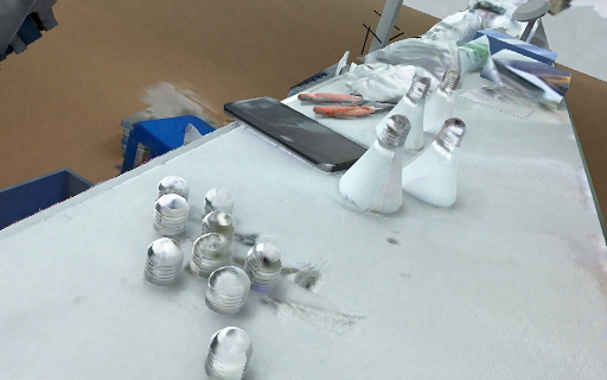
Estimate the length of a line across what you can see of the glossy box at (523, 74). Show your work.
True size ~ 20.9 cm
Endpoints: (487, 60), (565, 91)
Apparent size = sqrt((565 - 487)**2 + (91 - 60)**2) = 84 px
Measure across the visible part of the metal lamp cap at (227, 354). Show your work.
True size ~ 2.5 cm
Endpoints: (208, 349), (249, 360)
Apparent size = sqrt((249 - 208)**2 + (360 - 349)**2) = 42 px
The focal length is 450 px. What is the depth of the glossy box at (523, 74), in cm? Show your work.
Distance = focal length * true size / apparent size = 450 * 20.9 / 84 = 112.0 cm
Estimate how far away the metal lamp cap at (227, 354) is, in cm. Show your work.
Distance = focal length * true size / apparent size = 450 * 2.5 / 42 = 26.8 cm
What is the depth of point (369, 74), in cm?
80.4
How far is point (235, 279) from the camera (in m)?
0.303
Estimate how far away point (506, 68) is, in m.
1.210
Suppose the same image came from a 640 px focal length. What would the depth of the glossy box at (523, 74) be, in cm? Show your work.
Distance = focal length * true size / apparent size = 640 * 20.9 / 84 = 159.2 cm
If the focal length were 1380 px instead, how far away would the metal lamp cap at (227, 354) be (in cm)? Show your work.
Distance = focal length * true size / apparent size = 1380 * 2.5 / 42 = 82.1 cm
